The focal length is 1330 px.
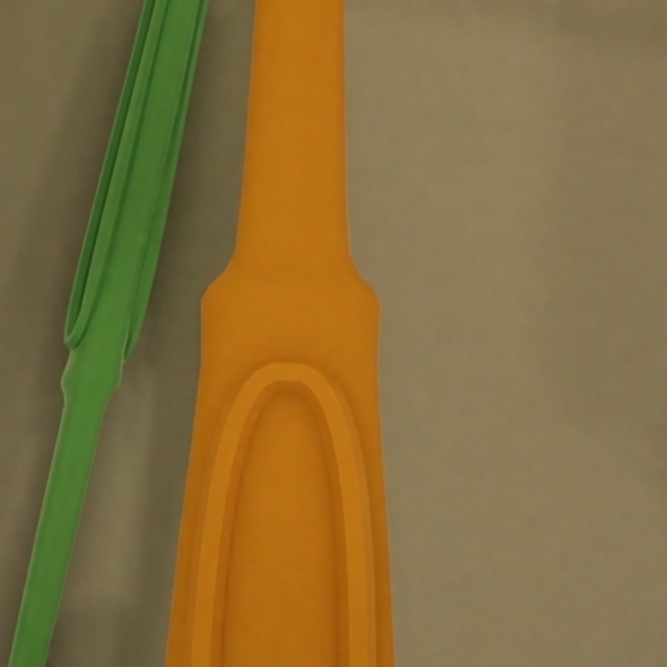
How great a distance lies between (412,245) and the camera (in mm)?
248

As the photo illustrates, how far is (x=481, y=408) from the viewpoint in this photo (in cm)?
23.9

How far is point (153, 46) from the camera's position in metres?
0.235

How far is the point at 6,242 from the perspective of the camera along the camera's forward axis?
9.68 inches

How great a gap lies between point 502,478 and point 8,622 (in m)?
0.089

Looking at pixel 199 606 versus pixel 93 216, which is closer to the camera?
pixel 199 606

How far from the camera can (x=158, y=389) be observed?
0.782 ft

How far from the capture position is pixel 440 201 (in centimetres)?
25.1

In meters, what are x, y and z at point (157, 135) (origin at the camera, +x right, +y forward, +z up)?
(-0.031, 0.228, 0.035)

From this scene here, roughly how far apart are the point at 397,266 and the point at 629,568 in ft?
0.220

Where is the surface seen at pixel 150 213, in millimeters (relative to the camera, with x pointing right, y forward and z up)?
(-31, 224, 21)

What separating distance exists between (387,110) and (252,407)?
0.548 feet

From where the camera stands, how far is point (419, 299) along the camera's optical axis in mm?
245

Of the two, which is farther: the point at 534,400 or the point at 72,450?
the point at 534,400

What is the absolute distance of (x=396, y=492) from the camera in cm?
23.4

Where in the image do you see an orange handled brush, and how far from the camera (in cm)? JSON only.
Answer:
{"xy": [292, 313], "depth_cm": 10.0}

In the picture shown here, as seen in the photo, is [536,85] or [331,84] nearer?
[331,84]

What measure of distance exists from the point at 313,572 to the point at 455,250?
156mm
